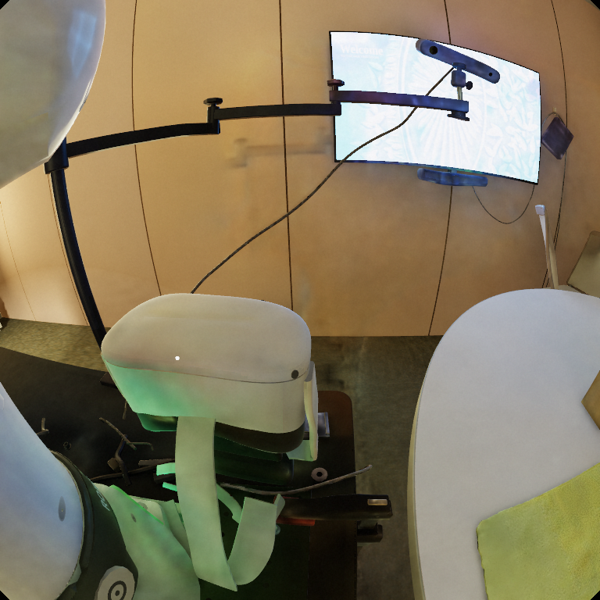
<question>Please report the distance between the lens and the cord at pixel (258,491). Report lengths in cm.</question>
<answer>Somewhere near 25.6 centimetres.</answer>
<question>From where the camera stands, is the headset at pixel (191,351) or point (420,469) closer?</question>
<answer>The headset at pixel (191,351), by the look of it.</answer>
<question>Is the gap between the camera and the chair at pixel (551,260) smaller than 200 centimetres? Return a boolean.</question>
<answer>True</answer>
